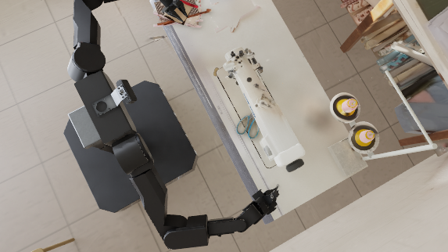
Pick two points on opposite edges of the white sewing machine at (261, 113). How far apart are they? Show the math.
Physical size ≈ 52.0 cm
Opposite edges: (229, 51), (288, 163)
Size in the image = sqrt((288 - 229)^2 + (163 - 51)^2) = 127 px
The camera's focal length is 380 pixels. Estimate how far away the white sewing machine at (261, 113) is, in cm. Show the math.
Depth = focal length * physical size / size in the image = 380 * 52.0 / 127 = 155.6 cm
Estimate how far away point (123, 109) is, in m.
1.452
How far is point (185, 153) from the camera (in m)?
2.203
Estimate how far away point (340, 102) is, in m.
1.596
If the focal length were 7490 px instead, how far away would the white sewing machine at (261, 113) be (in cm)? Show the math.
Depth = focal length * physical size / size in the image = 7490 * 52.0 / 127 = 3066.8 cm
